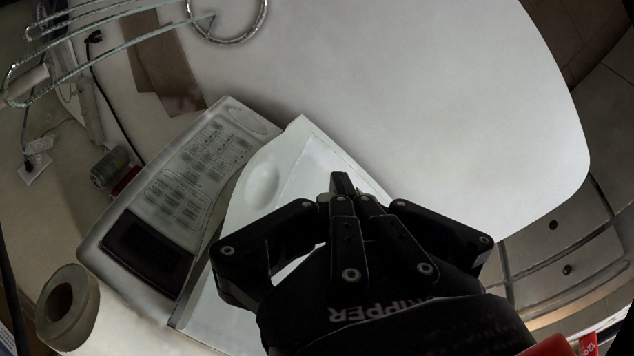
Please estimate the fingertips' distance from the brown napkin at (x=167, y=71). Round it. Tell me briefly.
About 14 inches.

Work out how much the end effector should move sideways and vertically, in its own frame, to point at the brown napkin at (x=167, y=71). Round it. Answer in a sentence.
The gripper should go 10 inches to the left and 3 inches up.

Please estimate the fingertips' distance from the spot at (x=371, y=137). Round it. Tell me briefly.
About 8 inches.

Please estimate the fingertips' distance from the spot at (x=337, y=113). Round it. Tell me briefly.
About 8 inches.

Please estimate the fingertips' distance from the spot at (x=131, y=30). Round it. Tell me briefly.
About 17 inches.

